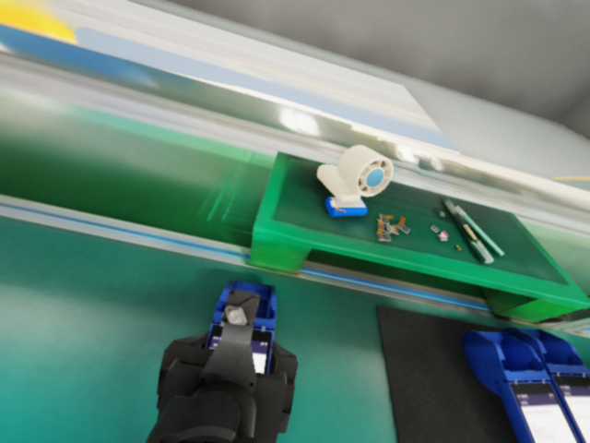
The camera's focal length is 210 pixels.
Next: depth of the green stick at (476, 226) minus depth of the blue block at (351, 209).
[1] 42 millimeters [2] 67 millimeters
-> 2
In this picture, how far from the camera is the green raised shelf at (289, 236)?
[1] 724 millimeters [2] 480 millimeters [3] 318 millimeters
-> 3
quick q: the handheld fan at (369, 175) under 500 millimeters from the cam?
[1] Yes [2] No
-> 1
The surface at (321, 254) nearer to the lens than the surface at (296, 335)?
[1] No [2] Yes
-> 1
